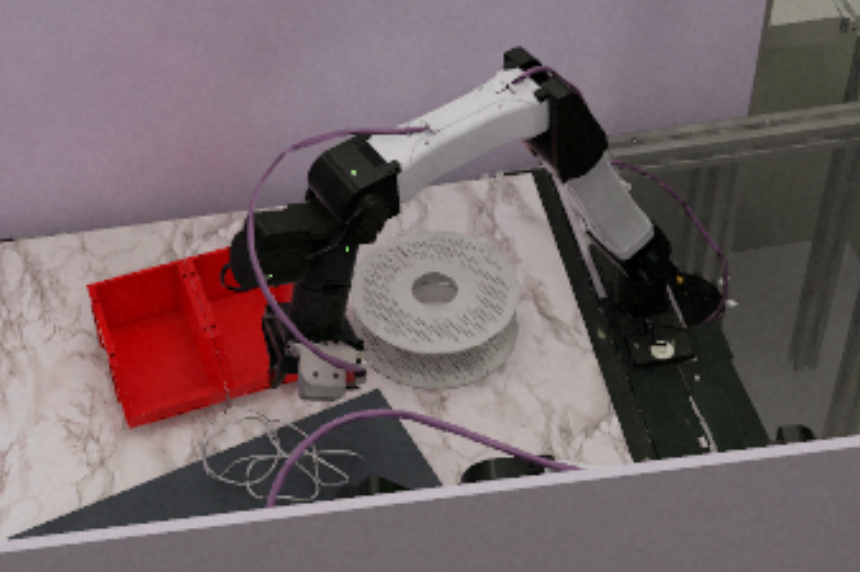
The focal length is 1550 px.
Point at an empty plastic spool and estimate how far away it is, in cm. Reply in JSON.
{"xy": [428, 308], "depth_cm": 182.3}
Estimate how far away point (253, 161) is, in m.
2.06
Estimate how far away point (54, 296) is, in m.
1.97
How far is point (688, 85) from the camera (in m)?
2.11
